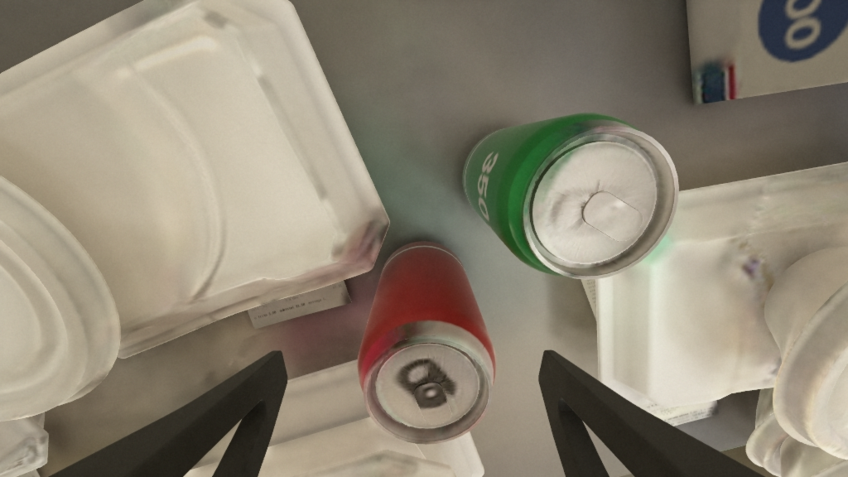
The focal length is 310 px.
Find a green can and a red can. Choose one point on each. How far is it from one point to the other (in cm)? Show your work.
Green can: at (577, 209), depth ≈ 11.2 cm
Red can: at (406, 378), depth ≈ 13.2 cm
Gap across the image ≈ 9.5 cm
Depth gap = 13.2 - 11.2 = 2.0 cm
Distance = √(gap across the image² + depth gap²) = √(9.5² + 2.0²) = 9.7 cm
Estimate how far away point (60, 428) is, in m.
0.284
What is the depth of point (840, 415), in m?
0.141
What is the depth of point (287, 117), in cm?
13.6
